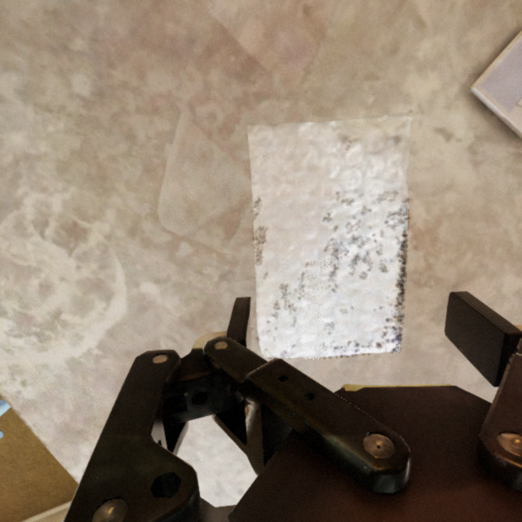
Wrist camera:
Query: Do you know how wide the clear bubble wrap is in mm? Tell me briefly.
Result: A grasp on the clear bubble wrap requires a jaw opening of about 81 millimeters.
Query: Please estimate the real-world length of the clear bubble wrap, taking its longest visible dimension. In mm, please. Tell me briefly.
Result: Measured end to end, the clear bubble wrap is approximately 126 millimeters.
